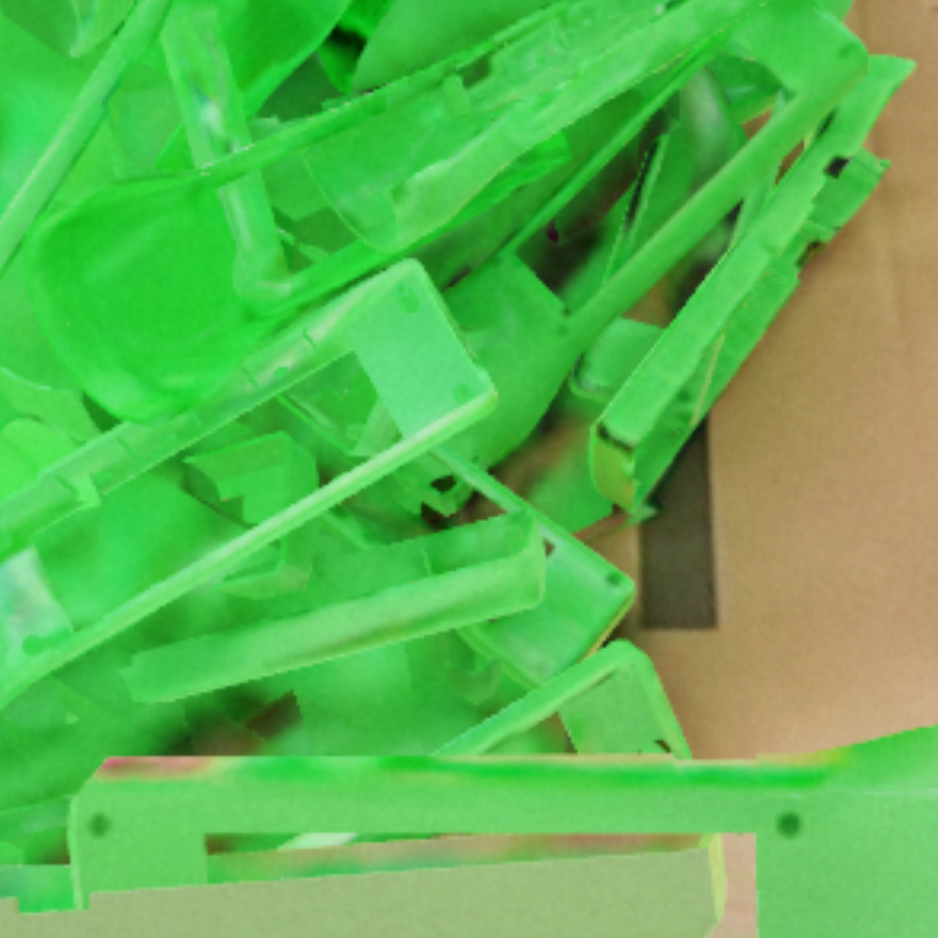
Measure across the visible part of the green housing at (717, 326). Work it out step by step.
True size ≈ 17.3 cm
Edges: (596, 489), (915, 62)
Size in pixels = √((915 - 596)² + (489 - 62)²) = 533 px
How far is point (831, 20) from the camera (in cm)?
39.9
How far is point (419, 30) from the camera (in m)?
0.42
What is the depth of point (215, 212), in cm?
33.1
